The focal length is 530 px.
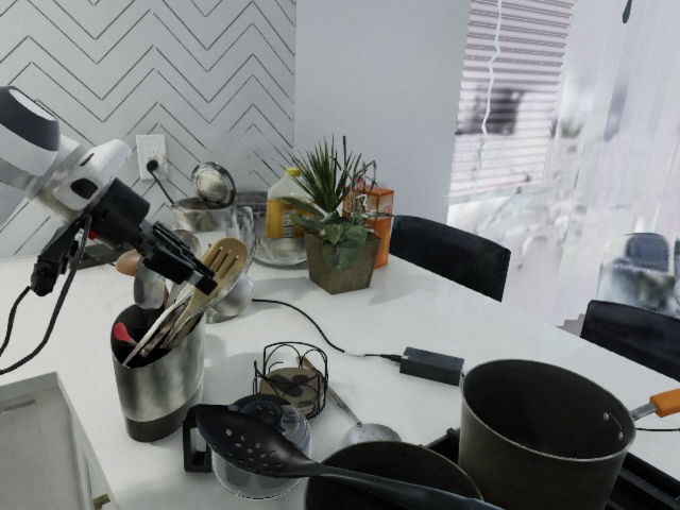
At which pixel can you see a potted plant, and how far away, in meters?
(340, 259), 1.171 meters

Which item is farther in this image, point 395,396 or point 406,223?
point 406,223

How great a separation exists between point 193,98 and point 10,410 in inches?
38.79

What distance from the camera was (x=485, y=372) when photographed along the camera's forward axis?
691 millimetres

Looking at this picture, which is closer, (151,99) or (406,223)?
(151,99)

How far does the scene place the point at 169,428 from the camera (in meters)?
0.765

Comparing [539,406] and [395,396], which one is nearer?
[539,406]

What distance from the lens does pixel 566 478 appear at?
53.9 cm

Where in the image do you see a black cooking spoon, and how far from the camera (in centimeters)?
(292, 458), 53.9 centimeters

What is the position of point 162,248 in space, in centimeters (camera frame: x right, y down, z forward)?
(-20.9, -0.8, 62.2)

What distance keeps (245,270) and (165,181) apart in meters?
0.537

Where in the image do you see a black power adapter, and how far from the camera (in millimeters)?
(409, 364), 948 millimeters

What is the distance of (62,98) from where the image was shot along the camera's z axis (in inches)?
53.36

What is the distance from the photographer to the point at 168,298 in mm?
867

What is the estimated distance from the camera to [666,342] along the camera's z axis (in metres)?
1.170

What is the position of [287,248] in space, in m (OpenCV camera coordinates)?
(-0.135, -0.018, 1.359)

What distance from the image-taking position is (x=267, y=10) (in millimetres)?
1611

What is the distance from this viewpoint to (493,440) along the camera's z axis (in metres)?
0.566

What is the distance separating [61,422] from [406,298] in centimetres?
76.8

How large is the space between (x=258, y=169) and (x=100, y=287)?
0.686 meters
